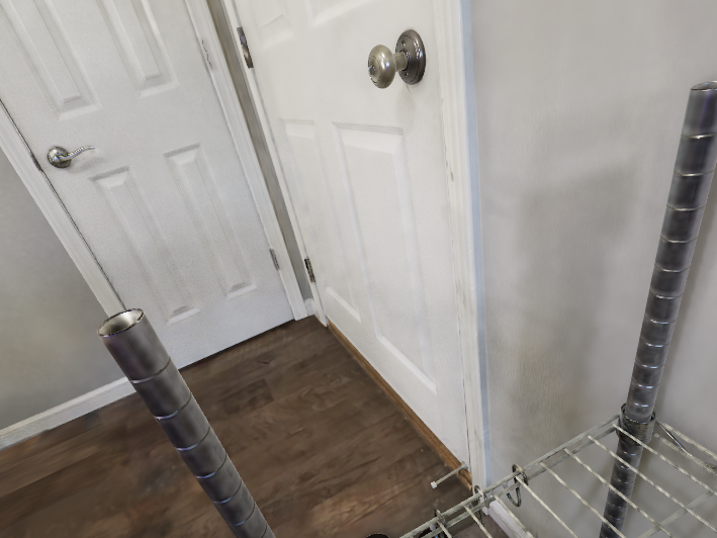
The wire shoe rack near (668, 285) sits 34.9 centimeters from the camera.
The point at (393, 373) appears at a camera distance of 119.6 centimeters.
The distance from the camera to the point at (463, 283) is 66.5 centimeters.
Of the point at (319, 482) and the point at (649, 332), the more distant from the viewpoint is the point at (319, 482).
